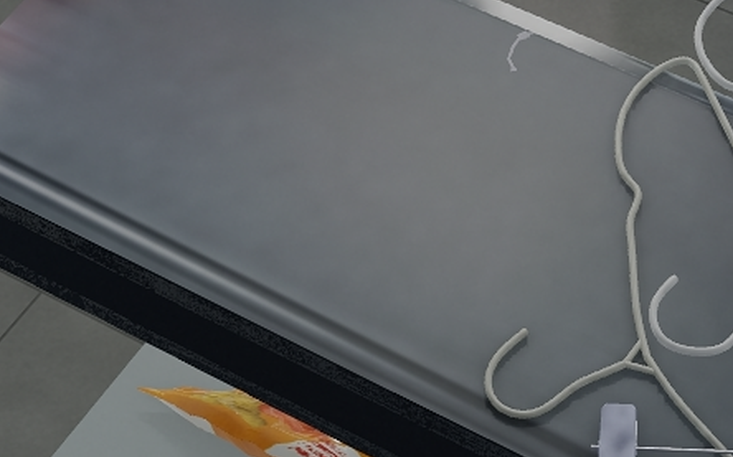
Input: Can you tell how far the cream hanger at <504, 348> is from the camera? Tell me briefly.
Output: About 1.58 m from the camera.
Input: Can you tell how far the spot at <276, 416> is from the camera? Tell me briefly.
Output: About 2.08 m from the camera.
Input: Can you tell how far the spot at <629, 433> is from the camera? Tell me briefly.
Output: About 1.52 m from the camera.
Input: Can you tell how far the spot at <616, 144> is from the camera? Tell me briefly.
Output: About 1.67 m from the camera.
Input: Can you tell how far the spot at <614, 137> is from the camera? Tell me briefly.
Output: About 1.68 m from the camera.
